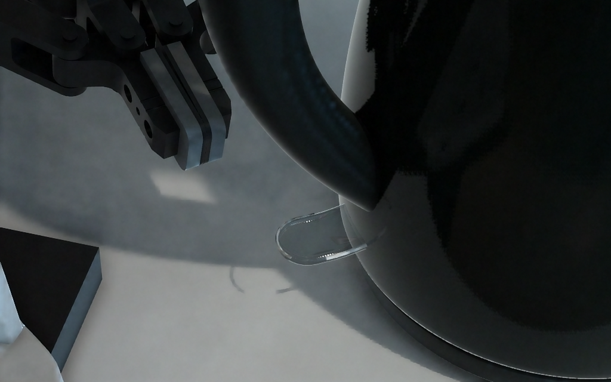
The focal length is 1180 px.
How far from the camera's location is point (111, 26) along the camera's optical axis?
392 millimetres

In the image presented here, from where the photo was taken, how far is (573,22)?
29.4cm

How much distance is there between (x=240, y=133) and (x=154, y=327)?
0.103 m

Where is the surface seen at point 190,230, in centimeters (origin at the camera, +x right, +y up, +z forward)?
(-4.3, -1.5, 44.0)

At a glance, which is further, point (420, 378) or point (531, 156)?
point (420, 378)

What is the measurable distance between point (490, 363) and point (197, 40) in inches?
5.75

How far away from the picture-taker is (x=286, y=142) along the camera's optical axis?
1.117ft

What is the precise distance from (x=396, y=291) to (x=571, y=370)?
0.061m

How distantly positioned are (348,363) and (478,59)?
0.435ft

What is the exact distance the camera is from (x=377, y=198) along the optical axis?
0.371 metres

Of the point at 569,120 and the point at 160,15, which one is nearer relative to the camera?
the point at 569,120

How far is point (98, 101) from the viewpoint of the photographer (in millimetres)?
487

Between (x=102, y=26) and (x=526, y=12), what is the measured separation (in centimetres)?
15.4

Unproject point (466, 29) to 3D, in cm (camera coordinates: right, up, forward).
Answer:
(4.3, 4.3, 31.4)

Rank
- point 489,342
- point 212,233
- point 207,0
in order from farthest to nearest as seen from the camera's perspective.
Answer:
point 212,233 → point 489,342 → point 207,0

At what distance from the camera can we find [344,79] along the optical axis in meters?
0.391

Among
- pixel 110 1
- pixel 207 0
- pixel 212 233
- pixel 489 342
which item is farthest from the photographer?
pixel 212 233

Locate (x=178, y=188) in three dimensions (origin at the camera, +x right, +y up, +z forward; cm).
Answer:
(-4.9, 0.1, 45.5)

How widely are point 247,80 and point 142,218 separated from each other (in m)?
0.140

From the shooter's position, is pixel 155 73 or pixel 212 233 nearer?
pixel 155 73

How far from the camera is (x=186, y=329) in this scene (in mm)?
408

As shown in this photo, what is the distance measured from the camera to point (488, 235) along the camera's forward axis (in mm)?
341

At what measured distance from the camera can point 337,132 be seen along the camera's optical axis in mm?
344
